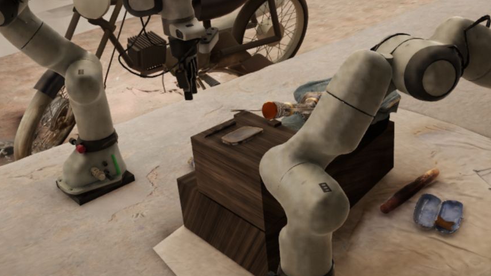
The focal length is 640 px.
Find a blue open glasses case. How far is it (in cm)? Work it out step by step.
Location: (430, 215)
Edge pixels: (415, 208), (461, 220)
Apparent span = sqrt((461 - 415)^2 + (220 - 208)^2) = 48 px
Actual span: about 12.5 cm
Depth = focal length * actual span / apparent span = 640 * 12.5 / 48 = 166.7 cm
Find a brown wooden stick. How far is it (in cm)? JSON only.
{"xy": [427, 177], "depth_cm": 191.8}
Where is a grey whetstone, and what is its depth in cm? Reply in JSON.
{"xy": [252, 133], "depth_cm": 160.6}
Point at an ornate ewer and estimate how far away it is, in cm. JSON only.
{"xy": [309, 99], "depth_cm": 178.5}
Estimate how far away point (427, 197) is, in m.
1.84
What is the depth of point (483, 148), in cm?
209.1
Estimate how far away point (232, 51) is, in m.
3.29
